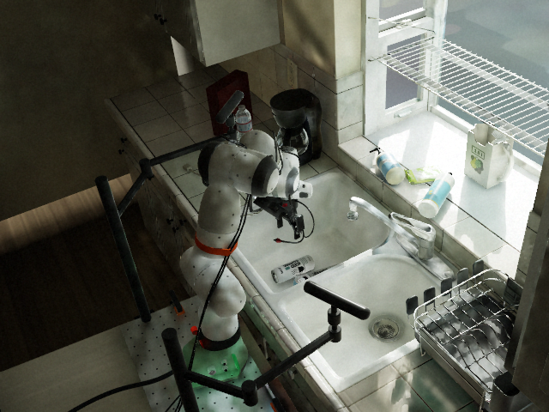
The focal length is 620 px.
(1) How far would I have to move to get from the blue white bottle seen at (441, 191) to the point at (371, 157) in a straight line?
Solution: ~0.36 m.
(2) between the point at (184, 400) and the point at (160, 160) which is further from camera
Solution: The point at (160, 160).
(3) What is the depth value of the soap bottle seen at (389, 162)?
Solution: ~2.12 m.
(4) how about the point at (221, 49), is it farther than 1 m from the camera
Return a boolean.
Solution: True
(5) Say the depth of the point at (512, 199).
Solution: ~2.01 m.
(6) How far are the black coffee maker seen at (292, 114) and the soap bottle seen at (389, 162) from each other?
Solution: ~0.40 m.
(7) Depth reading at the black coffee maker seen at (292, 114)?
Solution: ~2.27 m.
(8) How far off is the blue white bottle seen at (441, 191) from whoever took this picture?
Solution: ~1.99 m.
